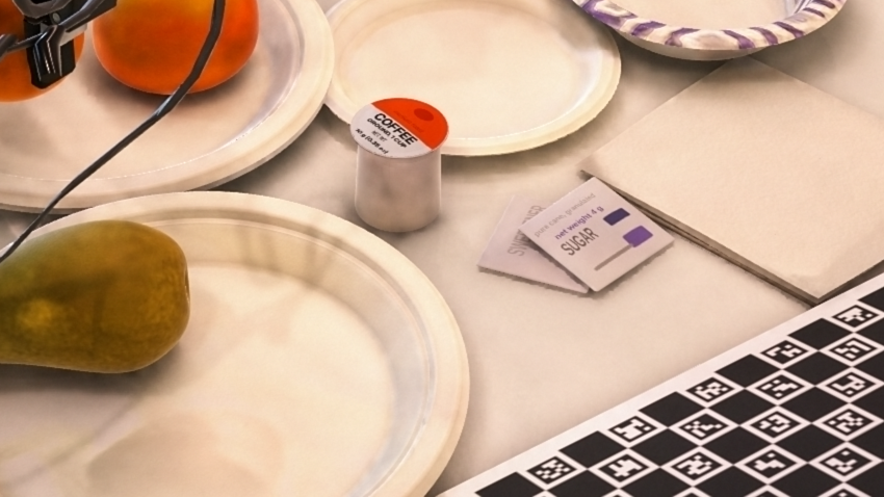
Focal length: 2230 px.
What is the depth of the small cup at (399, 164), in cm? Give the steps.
Real span ≈ 5.9 cm
Edge pixels: (399, 97), (399, 231)
Span in the image = 231 - 97 = 134 px
Distance from the camera = focal length * real span / span in the image = 2230 * 5.9 / 134 = 98.2 cm
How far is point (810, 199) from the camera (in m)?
1.009
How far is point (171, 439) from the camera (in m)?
0.874
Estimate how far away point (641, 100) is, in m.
1.070
